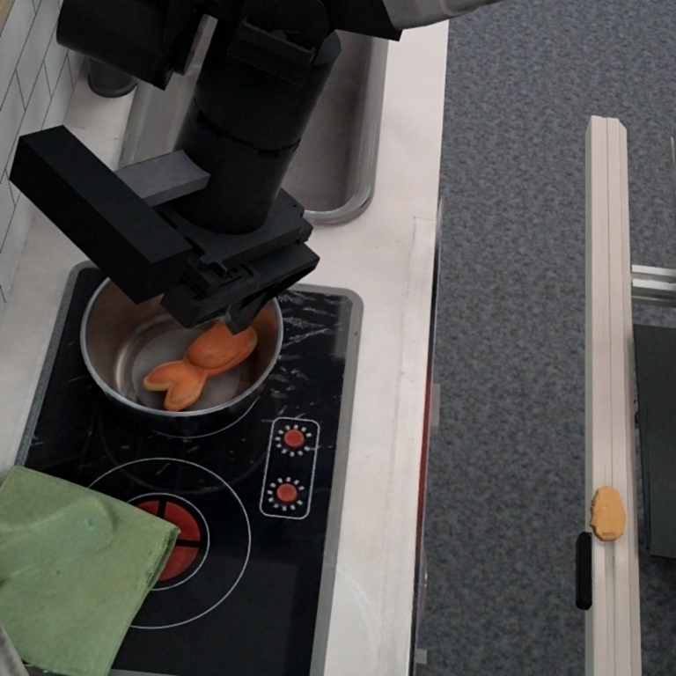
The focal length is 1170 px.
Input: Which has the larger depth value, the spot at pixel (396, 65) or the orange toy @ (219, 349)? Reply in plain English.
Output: It would be the spot at pixel (396, 65).
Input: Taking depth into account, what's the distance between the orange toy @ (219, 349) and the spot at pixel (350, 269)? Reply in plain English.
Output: Estimated: 12.3 centimeters.
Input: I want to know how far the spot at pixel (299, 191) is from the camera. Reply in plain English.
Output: Approximately 91.7 centimeters.
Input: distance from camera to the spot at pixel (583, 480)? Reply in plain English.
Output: Around 144.3 centimeters.
